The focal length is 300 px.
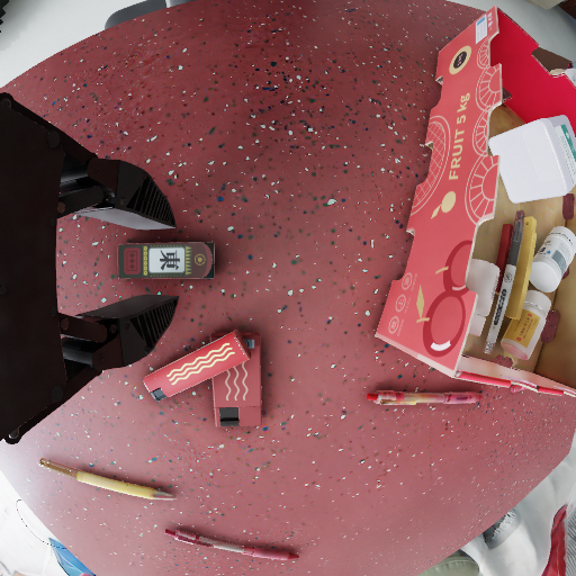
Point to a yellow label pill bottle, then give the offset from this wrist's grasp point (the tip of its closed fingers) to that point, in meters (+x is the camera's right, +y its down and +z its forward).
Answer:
(533,317), offset (0.316, 0.045, 0.044)

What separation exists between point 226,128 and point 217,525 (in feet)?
1.122

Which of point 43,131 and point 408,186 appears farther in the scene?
point 408,186

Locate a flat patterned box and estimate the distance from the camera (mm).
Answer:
[137,263], 177 mm

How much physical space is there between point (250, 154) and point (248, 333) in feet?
0.410

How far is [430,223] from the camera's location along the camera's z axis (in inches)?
7.34

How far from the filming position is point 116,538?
0.197m

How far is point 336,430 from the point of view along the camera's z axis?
0.744 ft

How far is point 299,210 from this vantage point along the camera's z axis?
206mm

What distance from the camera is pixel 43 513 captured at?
0.177 metres

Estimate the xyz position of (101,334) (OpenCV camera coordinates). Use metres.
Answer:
(-0.073, 0.018, 0.101)

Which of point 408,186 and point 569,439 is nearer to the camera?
point 408,186

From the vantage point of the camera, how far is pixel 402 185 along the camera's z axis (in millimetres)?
218

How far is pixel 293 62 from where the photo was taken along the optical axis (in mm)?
193

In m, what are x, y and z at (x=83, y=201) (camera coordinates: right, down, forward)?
(-0.075, -0.031, 0.089)

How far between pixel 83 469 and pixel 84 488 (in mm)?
26

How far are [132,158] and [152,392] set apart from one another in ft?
0.545

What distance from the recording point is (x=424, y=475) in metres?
0.253

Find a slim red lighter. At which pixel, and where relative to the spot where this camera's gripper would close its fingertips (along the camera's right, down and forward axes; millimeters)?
(218, 352), offset (36, 57, 6)
